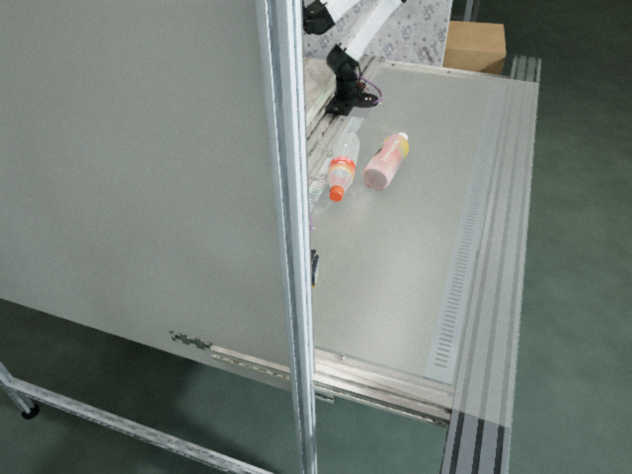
camera to the drink bottle at pixel column 378, row 169 distance pls
Use meters. Roughly is fine. -> The drink bottle at pixel column 378, row 169 sits about 1.2 m away.
Compared with pixel column 629, row 469, is the clear bottle at pixel column 344, row 175 farther from the camera? Write 1 for yes and 0 for no. -> 0
depth of pixel column 338, row 117
Use meters. Roughly is fine. -> 1.5 m.
